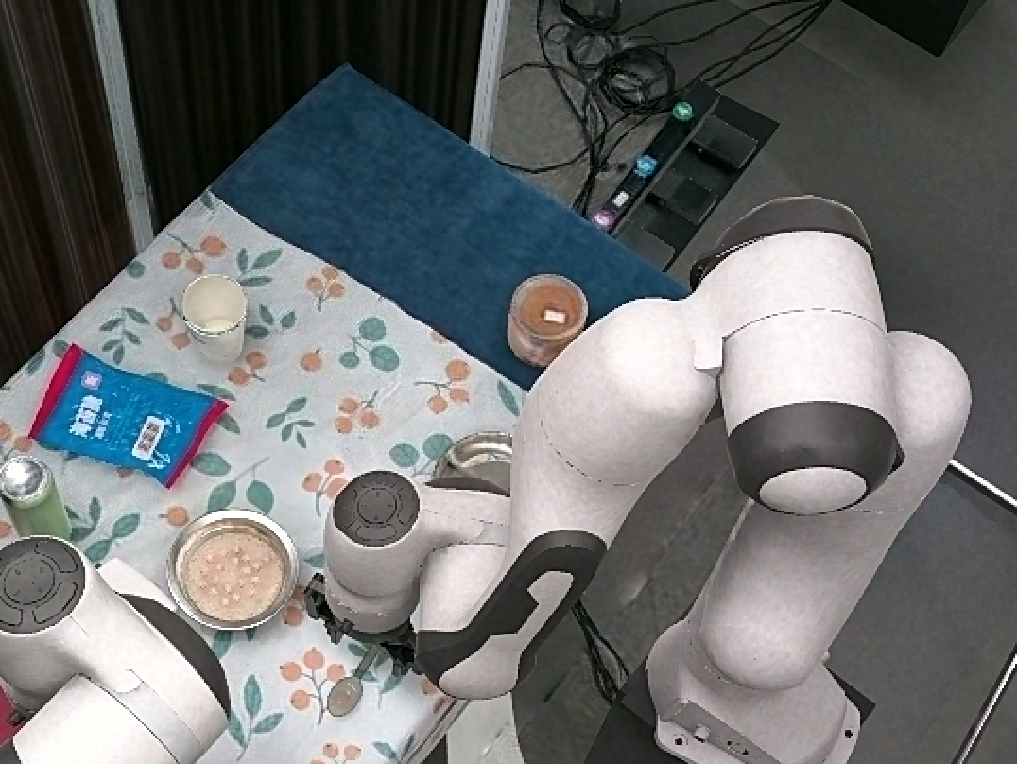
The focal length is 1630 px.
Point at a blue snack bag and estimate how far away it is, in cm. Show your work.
Pixel: (87, 426)
Edges: (47, 389), (198, 446)
Apparent size = √((198 − 47)² + (446 − 389)²) = 161 px
Real size ≈ 17.8 cm
Distance = focal length × real size / apparent size = 1630 × 17.8 / 161 = 180.2 cm
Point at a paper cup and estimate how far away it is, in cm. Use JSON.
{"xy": [212, 305], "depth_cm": 179.4}
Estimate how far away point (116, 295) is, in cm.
183.3
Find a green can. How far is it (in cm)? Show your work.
Pixel: (38, 492)
Edges: (6, 511), (58, 493)
Apparent size = √((58 − 6)² + (511 − 493)²) = 55 px
Real size ≈ 5.4 cm
Distance = focal length × real size / apparent size = 1630 × 5.4 / 55 = 160.0 cm
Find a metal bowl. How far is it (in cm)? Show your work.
Pixel: (235, 524)
Edges: (166, 569), (300, 569)
Apparent size = 300 − 166 = 134 px
Real size ≈ 13.6 cm
Distance = focal length × real size / apparent size = 1630 × 13.6 / 134 = 165.4 cm
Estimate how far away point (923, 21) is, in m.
2.92
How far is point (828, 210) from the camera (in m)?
1.07
